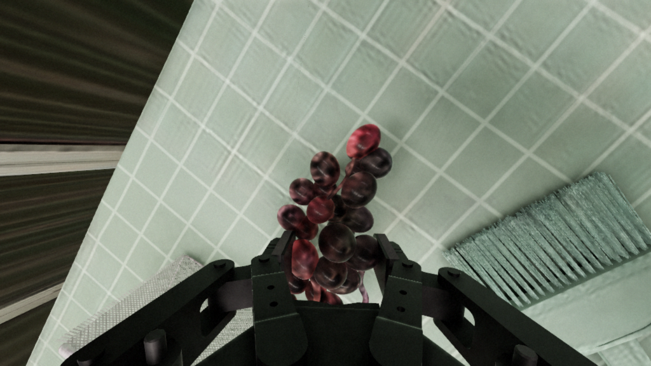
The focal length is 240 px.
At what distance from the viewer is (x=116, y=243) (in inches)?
10.60

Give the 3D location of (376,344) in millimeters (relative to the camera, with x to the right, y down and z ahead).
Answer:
(12, 38, 57)

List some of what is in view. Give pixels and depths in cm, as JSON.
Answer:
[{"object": "dark red grapes", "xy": [347, 218], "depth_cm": 14.6}, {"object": "green hand brush", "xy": [575, 304], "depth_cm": 17.5}, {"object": "white wire mesh basket", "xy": [67, 350], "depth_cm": 14.6}]

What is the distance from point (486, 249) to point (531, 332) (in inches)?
5.33

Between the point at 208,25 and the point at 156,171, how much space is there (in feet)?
0.491

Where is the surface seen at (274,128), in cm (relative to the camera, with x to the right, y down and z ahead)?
(-4.6, -4.9, 21.3)

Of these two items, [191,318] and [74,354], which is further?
[191,318]

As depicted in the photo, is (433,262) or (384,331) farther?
(433,262)

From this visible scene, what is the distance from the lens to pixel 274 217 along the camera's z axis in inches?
8.91

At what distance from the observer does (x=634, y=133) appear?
0.537ft

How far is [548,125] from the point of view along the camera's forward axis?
17.3cm

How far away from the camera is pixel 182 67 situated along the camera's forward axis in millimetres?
222

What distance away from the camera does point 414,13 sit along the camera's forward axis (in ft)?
0.586

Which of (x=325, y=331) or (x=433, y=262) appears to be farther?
(x=433, y=262)

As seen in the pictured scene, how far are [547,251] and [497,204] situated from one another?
0.047 metres

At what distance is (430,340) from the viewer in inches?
2.73

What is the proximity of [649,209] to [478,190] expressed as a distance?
111 mm

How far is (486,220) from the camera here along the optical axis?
0.624 ft
